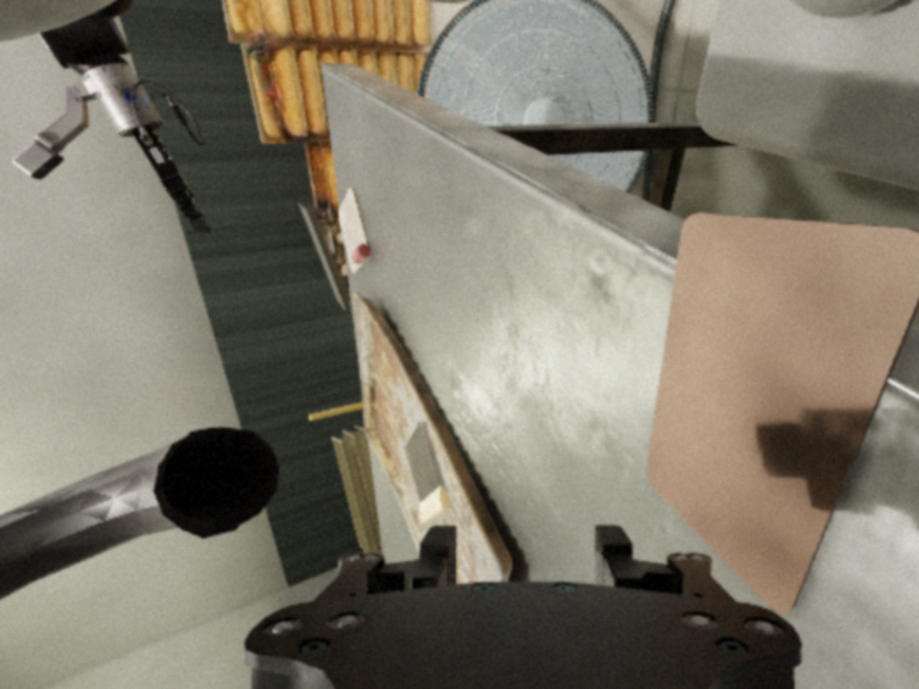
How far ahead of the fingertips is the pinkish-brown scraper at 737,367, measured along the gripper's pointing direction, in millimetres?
Approximately 40 mm.

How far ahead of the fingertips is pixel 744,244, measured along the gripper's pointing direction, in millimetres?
Approximately 23 mm.

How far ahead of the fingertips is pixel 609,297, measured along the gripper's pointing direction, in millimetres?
Approximately 100 mm.

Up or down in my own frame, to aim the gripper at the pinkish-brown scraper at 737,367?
Move the gripper up.

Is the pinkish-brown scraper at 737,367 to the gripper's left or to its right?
Right.

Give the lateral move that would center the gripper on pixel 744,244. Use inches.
That's 3.0 in right.

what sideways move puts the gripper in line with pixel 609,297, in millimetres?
Close to 42 mm right.

